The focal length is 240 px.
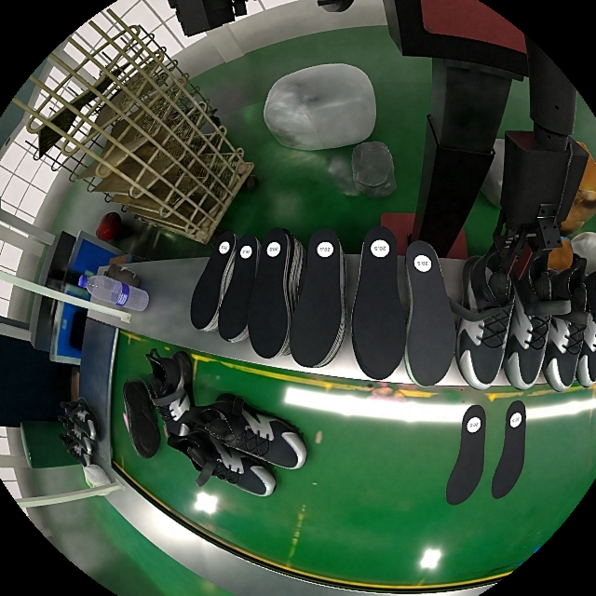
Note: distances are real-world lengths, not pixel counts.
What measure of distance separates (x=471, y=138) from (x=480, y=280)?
0.345 meters

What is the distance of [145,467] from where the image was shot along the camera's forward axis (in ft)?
1.737

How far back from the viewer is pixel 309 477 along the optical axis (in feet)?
1.302

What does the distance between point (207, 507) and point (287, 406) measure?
0.408 metres

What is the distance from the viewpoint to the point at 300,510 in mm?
378

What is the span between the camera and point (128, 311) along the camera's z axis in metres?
0.664

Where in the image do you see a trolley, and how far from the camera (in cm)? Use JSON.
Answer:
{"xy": [183, 196], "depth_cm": 108.0}

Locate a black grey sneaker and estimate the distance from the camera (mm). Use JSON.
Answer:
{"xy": [480, 363], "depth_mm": 290}

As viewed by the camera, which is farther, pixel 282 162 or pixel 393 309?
pixel 282 162

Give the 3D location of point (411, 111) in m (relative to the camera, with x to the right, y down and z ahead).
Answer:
(0.903, -1.491, 1.355)

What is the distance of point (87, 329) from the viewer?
0.771m

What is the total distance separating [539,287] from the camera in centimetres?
24.1

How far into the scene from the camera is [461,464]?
0.305 metres

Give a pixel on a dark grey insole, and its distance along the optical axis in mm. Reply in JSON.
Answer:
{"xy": [384, 334], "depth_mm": 319}

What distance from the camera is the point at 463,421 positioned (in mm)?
330

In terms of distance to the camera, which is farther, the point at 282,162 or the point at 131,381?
the point at 282,162

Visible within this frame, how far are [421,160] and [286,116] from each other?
0.890 meters

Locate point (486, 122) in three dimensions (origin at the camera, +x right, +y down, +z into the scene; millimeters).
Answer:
(393, -365, 291)

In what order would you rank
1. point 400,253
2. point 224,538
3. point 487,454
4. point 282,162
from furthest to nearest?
point 282,162
point 400,253
point 224,538
point 487,454

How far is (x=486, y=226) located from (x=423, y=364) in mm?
1221
